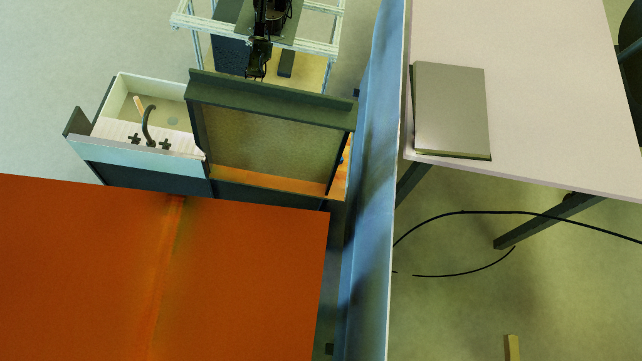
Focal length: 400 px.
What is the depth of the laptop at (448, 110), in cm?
118.4
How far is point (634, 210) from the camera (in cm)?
194.5
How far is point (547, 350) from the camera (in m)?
1.598
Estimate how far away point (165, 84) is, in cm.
125.5
